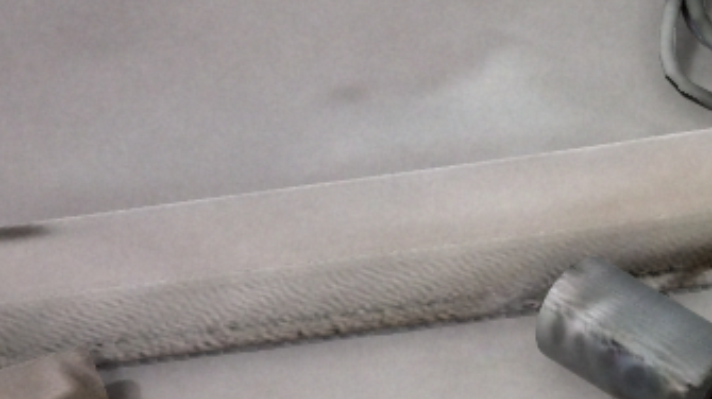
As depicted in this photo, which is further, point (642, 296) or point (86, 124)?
point (86, 124)

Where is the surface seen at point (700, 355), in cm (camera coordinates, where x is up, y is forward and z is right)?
(-4.2, 95.6, 9.3)

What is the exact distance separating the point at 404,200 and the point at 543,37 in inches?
4.82

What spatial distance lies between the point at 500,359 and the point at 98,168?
6.11 inches

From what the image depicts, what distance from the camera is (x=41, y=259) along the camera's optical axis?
1010 mm

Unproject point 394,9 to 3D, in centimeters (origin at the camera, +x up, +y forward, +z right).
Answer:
(6.1, 113.3, 1.2)

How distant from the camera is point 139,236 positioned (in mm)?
1013

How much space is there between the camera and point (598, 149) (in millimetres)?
1021

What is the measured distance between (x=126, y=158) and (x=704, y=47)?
0.183 metres

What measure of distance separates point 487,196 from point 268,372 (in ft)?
0.264

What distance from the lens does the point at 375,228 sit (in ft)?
3.299

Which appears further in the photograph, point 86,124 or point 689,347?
point 86,124

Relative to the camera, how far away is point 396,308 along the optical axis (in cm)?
101.3

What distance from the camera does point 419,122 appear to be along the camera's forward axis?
109.0 centimetres

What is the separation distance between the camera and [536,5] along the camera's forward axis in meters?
1.127

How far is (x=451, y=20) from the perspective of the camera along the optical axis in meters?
1.126
